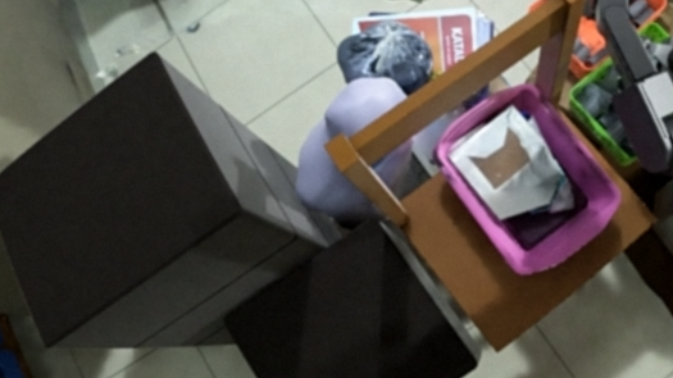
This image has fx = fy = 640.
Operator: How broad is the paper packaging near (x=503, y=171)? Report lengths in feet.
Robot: 0.5 ft
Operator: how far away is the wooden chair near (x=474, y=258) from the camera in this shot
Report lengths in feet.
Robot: 4.0 ft
